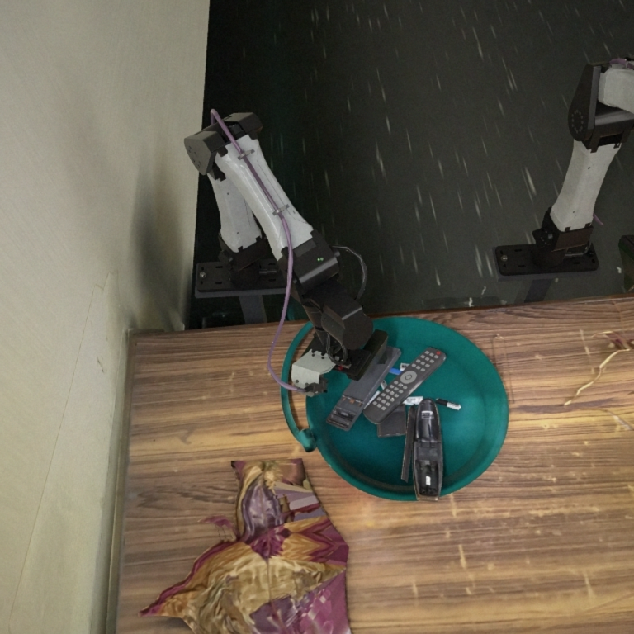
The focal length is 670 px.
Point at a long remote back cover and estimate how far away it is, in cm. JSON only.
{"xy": [410, 423], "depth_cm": 118.9}
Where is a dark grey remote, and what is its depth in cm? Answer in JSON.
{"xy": [348, 403], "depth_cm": 121.0}
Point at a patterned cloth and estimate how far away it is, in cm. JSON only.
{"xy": [281, 562], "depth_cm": 105.8}
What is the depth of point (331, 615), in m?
1.032
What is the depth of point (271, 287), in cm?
136.0
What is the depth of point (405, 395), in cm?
118.5
